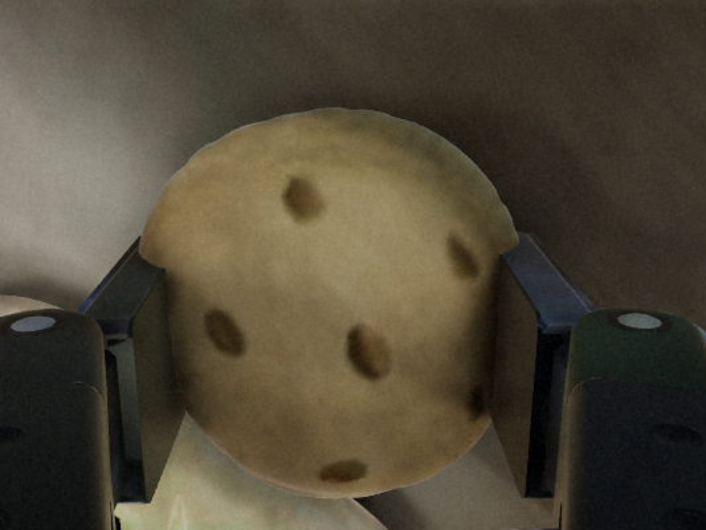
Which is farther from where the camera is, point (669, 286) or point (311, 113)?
point (669, 286)

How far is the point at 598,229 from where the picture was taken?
142 mm

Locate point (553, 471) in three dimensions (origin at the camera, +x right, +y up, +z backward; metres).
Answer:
(0.021, -0.021, -0.088)

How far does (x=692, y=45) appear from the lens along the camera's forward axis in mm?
133

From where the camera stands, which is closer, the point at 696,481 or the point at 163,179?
the point at 696,481

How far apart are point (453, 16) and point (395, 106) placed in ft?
0.05

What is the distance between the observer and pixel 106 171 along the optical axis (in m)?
0.14

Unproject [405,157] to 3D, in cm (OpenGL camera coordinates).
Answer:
(0.6, 1.3, -10.3)

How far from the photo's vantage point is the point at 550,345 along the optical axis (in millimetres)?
87

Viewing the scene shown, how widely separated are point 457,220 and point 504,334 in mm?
15

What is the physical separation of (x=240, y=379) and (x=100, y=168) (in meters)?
0.06

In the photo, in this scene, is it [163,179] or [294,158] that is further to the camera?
[163,179]

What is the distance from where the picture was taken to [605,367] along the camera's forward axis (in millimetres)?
68

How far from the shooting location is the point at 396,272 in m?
0.10

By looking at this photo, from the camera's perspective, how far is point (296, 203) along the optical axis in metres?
0.10

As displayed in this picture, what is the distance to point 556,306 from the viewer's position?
9.0 centimetres

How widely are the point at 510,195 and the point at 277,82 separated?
0.04m
